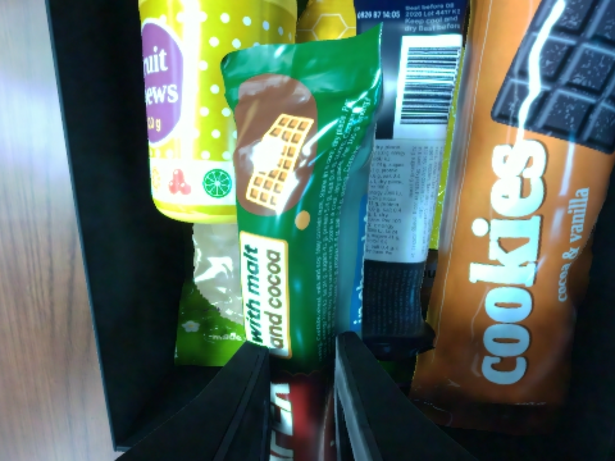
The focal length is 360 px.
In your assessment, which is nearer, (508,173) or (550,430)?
(508,173)

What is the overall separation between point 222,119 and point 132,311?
92mm

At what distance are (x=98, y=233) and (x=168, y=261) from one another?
6.1 centimetres

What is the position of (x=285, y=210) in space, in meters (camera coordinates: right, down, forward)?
(-0.005, -0.004, 0.070)

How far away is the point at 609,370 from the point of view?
0.12m

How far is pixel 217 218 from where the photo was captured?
0.12 metres

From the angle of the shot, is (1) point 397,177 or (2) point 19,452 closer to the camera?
(1) point 397,177

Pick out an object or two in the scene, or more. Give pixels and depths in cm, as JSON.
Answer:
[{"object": "orange cookie pack", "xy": [518, 128], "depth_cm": 11.0}]

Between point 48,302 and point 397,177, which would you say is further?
point 48,302

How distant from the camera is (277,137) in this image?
71 millimetres

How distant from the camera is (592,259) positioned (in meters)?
0.13

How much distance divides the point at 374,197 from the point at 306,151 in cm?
5.9

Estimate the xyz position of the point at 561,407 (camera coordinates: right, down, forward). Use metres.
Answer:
(0.097, 0.068, 0.143)

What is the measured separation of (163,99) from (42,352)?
0.683 feet

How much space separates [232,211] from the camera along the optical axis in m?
0.12

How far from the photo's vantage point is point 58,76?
0.10 meters

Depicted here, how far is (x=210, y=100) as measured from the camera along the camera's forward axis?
114 millimetres

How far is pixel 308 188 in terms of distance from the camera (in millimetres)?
70
